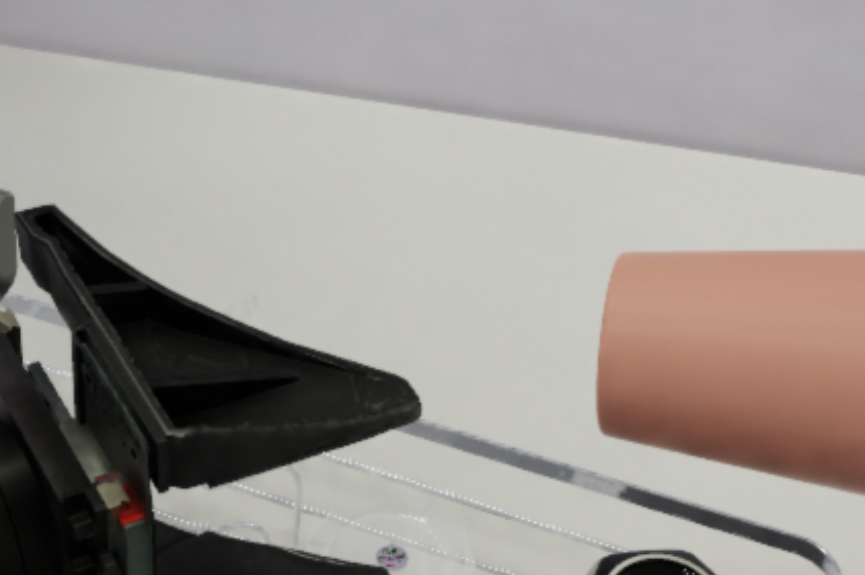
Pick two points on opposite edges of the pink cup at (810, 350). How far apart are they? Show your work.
True span ≈ 7.3 cm
Edges: (798, 480), (821, 250)
Apparent span = sqrt((821 - 798)^2 + (480 - 250)^2) = 231 px
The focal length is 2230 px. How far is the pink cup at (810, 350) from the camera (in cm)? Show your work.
Distance = focal length * true span / apparent span = 2230 * 7.3 / 231 = 70.5 cm
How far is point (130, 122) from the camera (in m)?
1.222
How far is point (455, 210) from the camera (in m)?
1.182
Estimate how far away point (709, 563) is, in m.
1.020
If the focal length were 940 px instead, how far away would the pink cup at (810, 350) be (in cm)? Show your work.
Distance = focal length * true span / apparent span = 940 * 7.3 / 231 = 29.7 cm
